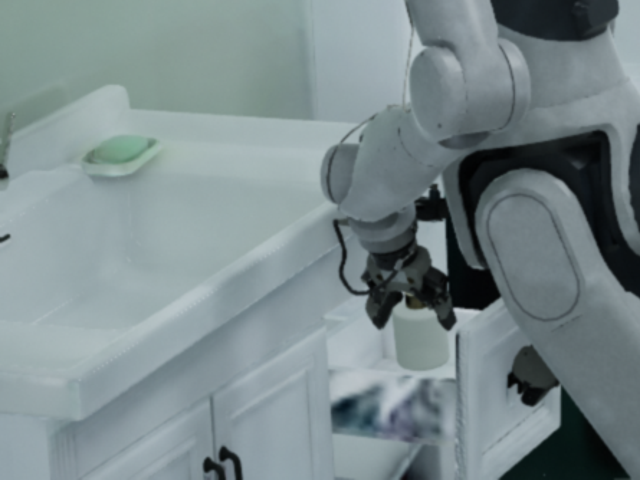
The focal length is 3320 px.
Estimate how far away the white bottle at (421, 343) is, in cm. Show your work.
Real span ≈ 7.8 cm
Edge pixels: (418, 309), (424, 370)
Span in pixels = √((424 - 418)² + (370 - 309)²) = 61 px
Depth = focal length · real span / span in pixels = 3320 · 7.8 / 61 = 424.5 cm
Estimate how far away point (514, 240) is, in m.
3.942
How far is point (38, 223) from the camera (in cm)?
415.5
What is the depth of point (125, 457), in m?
3.655
